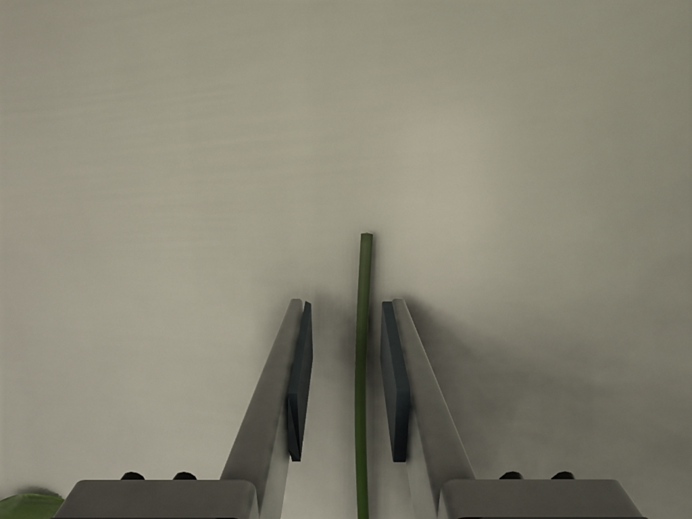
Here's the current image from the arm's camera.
When the surface at (449, 422) and the surface at (190, 198) are compared by camera distance, the farther is the surface at (190, 198).
The distance between the lens and the surface at (613, 342) is 0.125 m.
A string stretched from the surface at (644, 401) to the surface at (613, 342) would measure 0.019 m.
The range from the camera to the surface at (447, 321) is 0.139 m.
The segment joining the surface at (125, 40) and the surface at (190, 198) has a length of 0.064 m.
Judging by eye, the surface at (125, 40) is 0.161 m from the camera.
